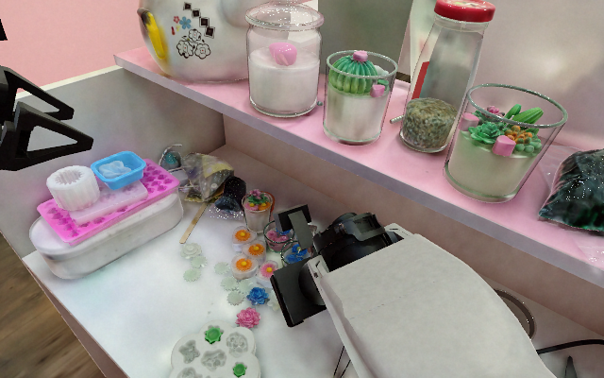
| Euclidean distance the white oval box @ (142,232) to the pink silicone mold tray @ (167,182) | 10.2 cm |
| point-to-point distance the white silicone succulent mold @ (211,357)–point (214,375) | 2.8 cm |
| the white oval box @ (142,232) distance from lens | 62.5 cm |
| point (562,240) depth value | 31.9 cm |
